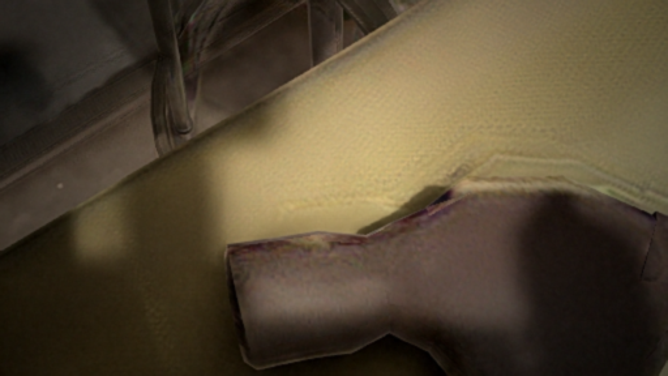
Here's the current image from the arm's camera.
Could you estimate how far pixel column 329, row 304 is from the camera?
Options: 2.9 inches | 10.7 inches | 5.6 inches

5.6 inches

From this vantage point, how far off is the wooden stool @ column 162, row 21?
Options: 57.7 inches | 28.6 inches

28.6 inches

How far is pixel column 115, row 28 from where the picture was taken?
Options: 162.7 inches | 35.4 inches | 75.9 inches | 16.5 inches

35.4 inches

